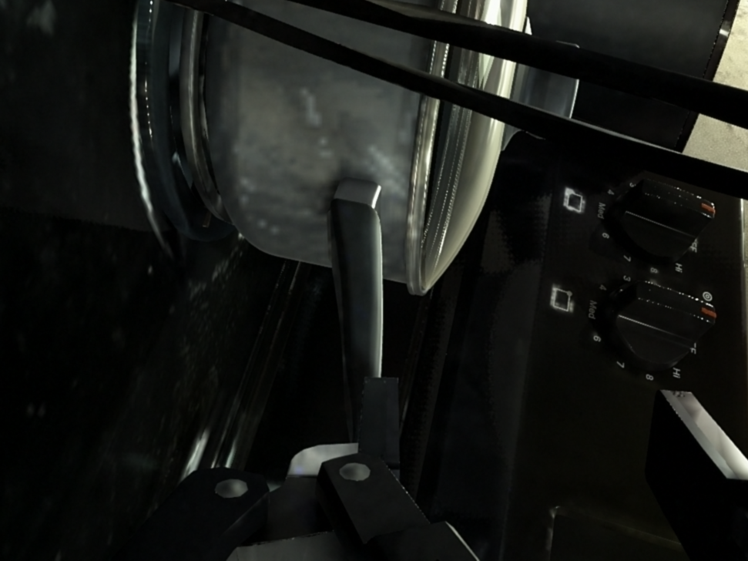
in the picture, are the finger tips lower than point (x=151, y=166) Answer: Yes.
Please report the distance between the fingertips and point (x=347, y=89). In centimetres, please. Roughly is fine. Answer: It's 13 centimeters.
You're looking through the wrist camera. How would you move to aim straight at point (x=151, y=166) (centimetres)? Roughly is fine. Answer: Approximately 11 centimeters to the left and 4 centimeters up.
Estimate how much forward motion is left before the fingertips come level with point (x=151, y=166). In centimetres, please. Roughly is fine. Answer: 12 centimeters.
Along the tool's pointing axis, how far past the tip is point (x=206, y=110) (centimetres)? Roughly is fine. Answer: Roughly 14 centimeters ahead of the tips.
